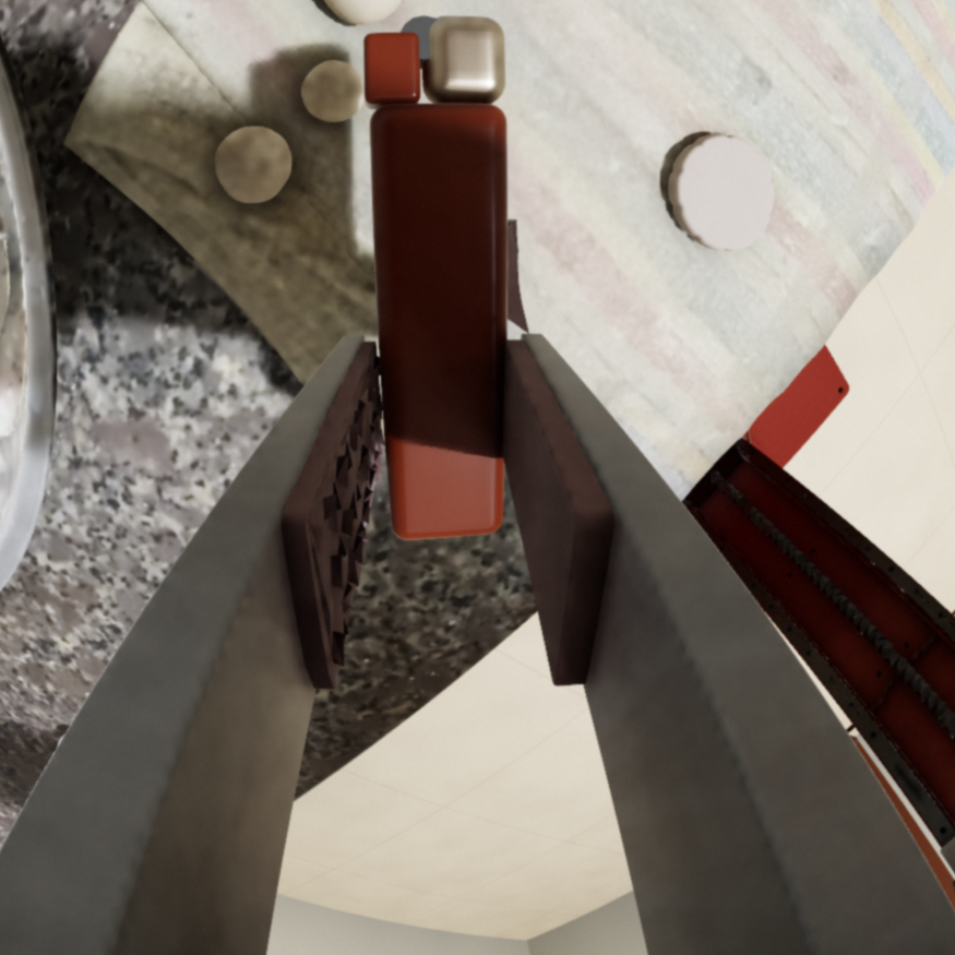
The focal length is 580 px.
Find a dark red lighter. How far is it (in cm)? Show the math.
Pixel: (419, 216)
Endpoints: (375, 279), (507, 275)
Size in the image = √((507 − 375)² + (279 − 275)²) = 132 px
Real size ≈ 1.9 cm
Distance = focal length × real size / size in the image = 580 × 1.9 / 132 = 8.3 cm
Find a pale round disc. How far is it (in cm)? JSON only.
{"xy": [740, 201], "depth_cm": 12.9}
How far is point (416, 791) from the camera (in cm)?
145.8
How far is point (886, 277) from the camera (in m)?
1.012
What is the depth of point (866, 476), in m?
1.214
